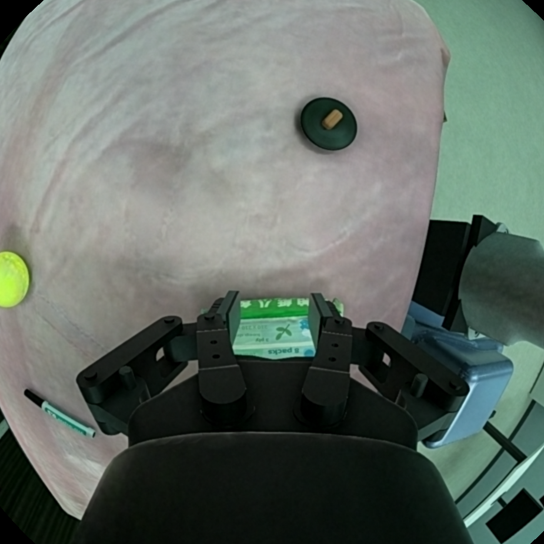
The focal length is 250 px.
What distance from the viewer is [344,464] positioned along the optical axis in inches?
0.89

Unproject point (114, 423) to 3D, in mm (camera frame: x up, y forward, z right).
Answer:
(-49, 60, -52)

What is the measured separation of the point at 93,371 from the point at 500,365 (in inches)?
23.31

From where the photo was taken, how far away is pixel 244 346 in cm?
21.4

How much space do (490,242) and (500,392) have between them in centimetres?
36.5

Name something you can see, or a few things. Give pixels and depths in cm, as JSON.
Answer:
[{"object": "marker pen", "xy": [84, 430], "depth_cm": 26.0}, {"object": "lid", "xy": [327, 131], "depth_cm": 21.5}, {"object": "yellow ball", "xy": [10, 272], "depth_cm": 17.5}]

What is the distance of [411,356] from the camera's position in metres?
0.083

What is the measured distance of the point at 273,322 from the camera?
212 mm

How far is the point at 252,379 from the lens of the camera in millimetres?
75

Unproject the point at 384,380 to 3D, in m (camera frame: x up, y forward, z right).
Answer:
(-0.048, 0.097, 0.050)

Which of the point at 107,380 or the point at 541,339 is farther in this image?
the point at 541,339

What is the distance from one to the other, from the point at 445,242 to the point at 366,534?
398 millimetres

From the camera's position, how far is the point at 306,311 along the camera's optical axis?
220 millimetres

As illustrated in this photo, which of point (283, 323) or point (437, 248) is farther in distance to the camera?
point (437, 248)

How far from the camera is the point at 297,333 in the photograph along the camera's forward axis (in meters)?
0.217

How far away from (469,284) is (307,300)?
0.224 m

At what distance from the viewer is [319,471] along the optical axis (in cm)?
2.1
